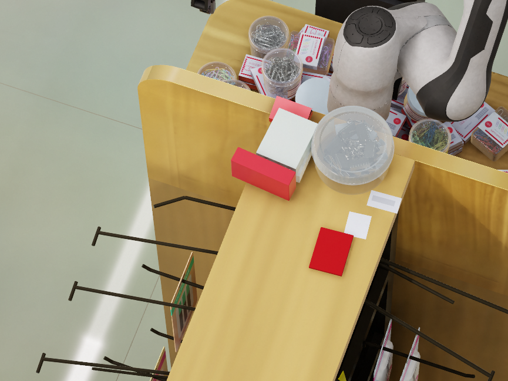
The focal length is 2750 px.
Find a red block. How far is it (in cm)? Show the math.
Pixel: (271, 174)
Opposite edges: (231, 159), (295, 188)
Apparent size = √((295 - 231)² + (188 - 159)²) = 70 px
Physical size ≈ 9.6 cm
Depth = focal length · physical size / apparent size = 2750 · 9.6 / 70 = 377.1 cm
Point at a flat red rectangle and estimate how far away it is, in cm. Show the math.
Pixel: (329, 256)
Opposite edges: (314, 246), (347, 256)
Apparent size = √((347 - 314)² + (256 - 246)²) = 34 px
Physical size ≈ 4.5 cm
Depth = focal length · physical size / apparent size = 2750 · 4.5 / 34 = 364.0 cm
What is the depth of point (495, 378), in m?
4.255
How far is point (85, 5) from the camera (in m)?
5.232
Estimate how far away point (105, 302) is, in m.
4.962
